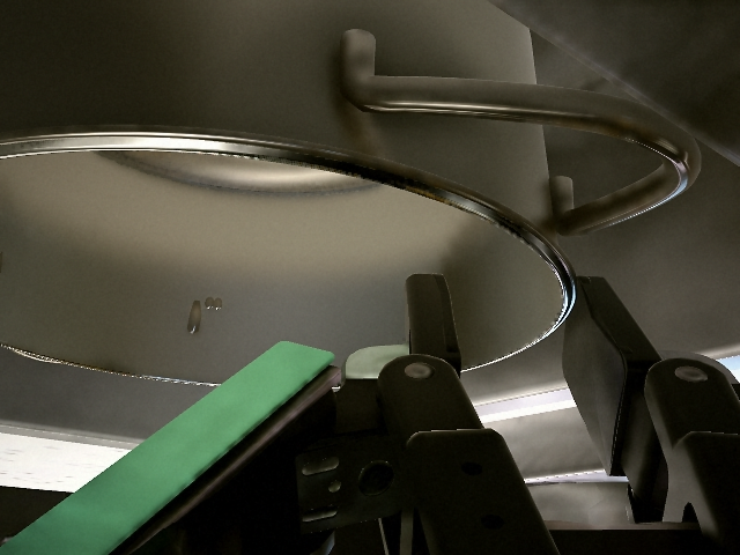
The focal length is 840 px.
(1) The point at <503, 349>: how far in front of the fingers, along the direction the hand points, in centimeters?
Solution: 1.1 cm
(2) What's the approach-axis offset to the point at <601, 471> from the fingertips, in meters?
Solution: 0.022 m
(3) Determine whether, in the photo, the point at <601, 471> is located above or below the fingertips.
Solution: Below
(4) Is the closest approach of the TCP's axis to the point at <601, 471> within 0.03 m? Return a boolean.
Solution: False
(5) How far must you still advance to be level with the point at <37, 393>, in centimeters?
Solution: 7.1 cm
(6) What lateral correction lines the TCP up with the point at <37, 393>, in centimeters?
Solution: Left 12.9 cm
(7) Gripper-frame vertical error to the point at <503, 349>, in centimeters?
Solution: Down 1.4 cm
